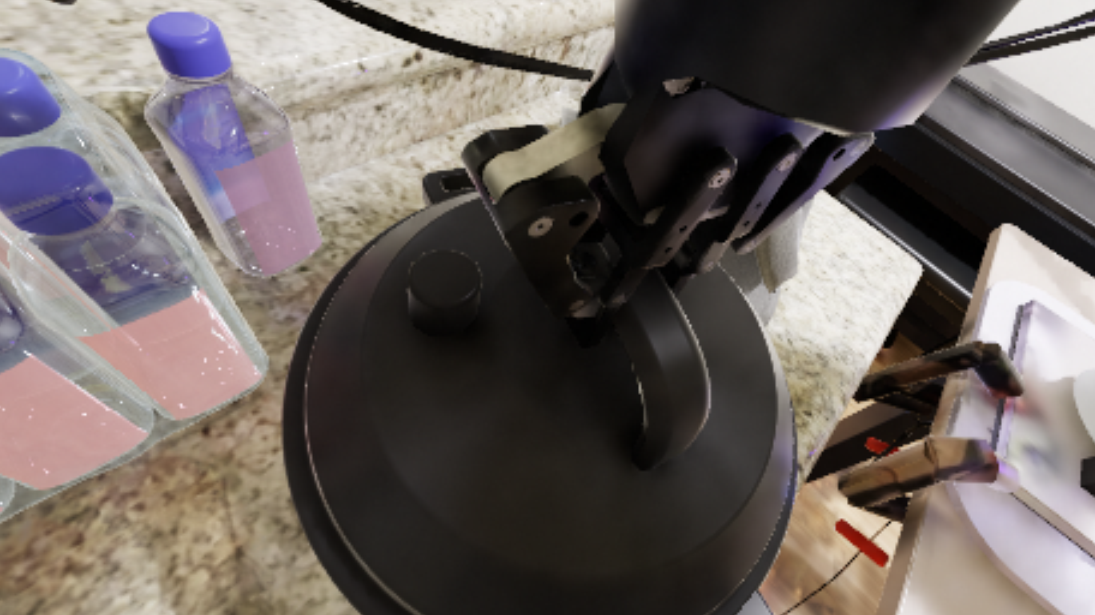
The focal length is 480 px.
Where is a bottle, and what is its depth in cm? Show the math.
Pixel: (253, 166)
Edges: (158, 14), (299, 263)
Size in pixels = √((299 - 158)² + (263 - 14)²) = 286 px
Actual size ≈ 17.3 cm
Distance from the camera = focal length · actual size / size in pixels = 480 · 17.3 / 286 = 29.0 cm
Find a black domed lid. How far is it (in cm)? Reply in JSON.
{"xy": [632, 563], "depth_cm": 18.2}
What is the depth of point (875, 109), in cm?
8.5
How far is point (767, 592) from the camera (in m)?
1.143
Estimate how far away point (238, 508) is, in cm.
28.2
